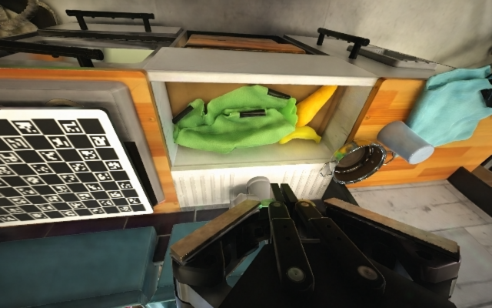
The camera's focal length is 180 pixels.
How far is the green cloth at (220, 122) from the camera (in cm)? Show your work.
Actual size ≈ 20.4 cm
Edge pixels: (173, 133), (278, 110)
Size in the image = √((278 − 173)² + (133 − 110)²) = 107 px
Depth = focal length × actual size ÷ size in the image = 180 × 20.4 ÷ 107 = 34.3 cm
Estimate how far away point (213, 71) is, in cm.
24.3
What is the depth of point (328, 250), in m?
0.08
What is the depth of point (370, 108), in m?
0.29
